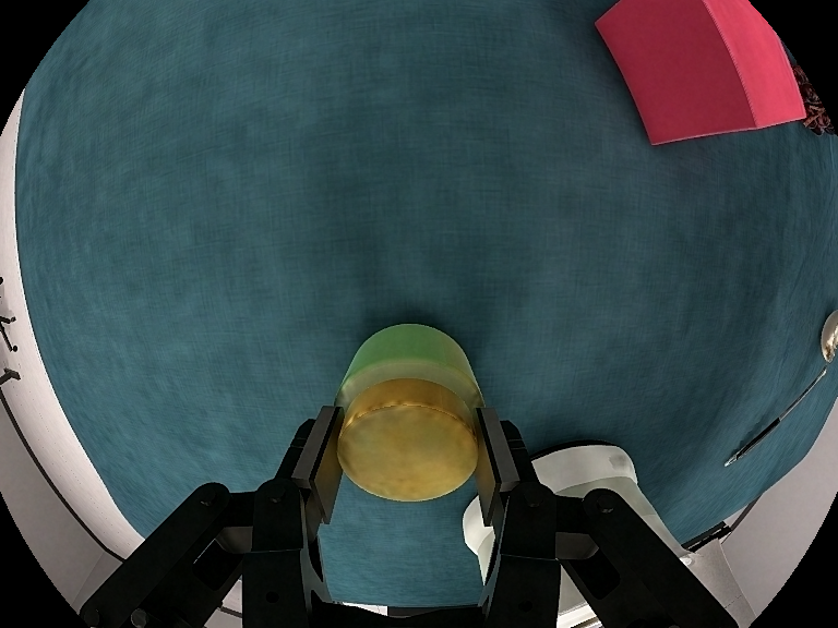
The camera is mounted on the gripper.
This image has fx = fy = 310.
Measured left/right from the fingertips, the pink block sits 11.0cm to the right.
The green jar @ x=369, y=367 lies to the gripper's left.
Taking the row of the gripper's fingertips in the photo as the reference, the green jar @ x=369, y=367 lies above it.
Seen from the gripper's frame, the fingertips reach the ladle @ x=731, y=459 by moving 35.2cm to the right, 14.3cm down and 4.7cm forward.
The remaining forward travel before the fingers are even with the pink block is 1.6cm.
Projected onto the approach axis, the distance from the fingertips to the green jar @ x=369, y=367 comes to 0.7cm.
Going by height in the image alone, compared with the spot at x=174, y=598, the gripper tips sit higher.
